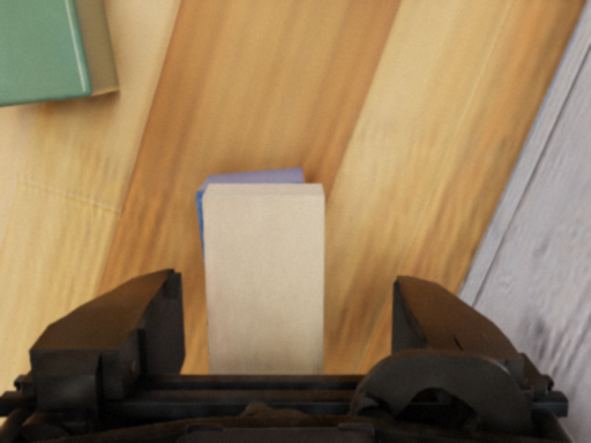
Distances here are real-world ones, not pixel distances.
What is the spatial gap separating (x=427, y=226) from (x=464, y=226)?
0.012m

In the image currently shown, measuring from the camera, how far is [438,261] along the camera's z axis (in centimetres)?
20.2

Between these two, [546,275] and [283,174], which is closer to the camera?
[546,275]

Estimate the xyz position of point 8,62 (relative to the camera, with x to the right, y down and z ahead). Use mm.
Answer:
(-70, -38, 155)

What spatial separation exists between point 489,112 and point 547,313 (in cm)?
6.8

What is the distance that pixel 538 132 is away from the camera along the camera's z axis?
186 mm

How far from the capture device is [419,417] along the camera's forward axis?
112 mm

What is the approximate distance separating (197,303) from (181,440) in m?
0.114

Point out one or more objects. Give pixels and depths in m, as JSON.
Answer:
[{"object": "natural wooden plank", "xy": [275, 253], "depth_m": 0.153}]

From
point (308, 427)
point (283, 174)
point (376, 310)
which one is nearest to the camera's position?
point (308, 427)

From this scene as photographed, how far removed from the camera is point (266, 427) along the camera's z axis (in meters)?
0.093

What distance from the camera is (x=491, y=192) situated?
19.6 centimetres

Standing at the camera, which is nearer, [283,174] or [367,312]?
[283,174]

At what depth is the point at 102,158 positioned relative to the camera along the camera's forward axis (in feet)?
0.629

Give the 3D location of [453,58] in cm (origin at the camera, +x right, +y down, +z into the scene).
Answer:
(4.6, -4.8, 18.6)

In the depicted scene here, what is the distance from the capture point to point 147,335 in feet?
0.394

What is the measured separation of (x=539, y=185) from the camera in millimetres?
174

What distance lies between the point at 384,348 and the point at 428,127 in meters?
0.073
